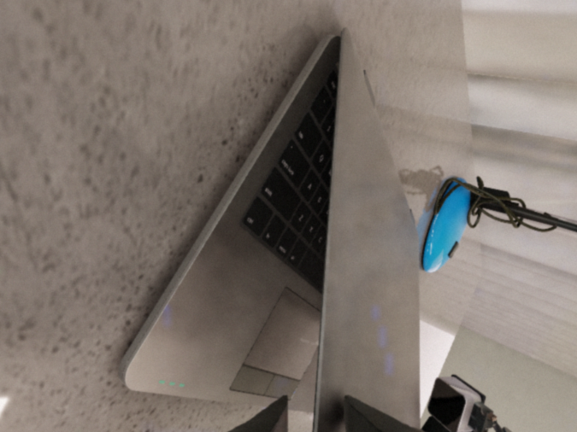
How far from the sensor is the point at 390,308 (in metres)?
0.279

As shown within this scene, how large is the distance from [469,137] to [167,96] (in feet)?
1.661

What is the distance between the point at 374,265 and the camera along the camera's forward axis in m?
0.241

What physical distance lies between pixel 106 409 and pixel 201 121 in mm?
139

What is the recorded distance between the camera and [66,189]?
146 millimetres

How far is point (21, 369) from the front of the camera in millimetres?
154

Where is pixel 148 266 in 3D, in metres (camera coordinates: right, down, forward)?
(-0.063, 0.023, 0.187)

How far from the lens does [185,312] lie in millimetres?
200

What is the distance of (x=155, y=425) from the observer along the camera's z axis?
226 millimetres

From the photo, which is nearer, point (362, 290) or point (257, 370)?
point (362, 290)

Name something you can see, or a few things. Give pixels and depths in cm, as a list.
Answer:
- grey laptop [342,283]: 17.6 cm
- blue desk lamp [439,233]: 54.7 cm

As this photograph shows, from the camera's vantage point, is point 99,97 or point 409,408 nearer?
point 99,97

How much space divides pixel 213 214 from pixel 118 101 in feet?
0.227

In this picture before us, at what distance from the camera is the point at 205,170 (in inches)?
7.70

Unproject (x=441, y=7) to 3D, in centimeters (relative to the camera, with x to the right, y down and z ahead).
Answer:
(13.1, -17.9, 35.5)

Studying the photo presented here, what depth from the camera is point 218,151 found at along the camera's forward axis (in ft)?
0.651

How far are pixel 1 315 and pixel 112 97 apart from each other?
0.275 ft

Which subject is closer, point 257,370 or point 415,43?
point 257,370
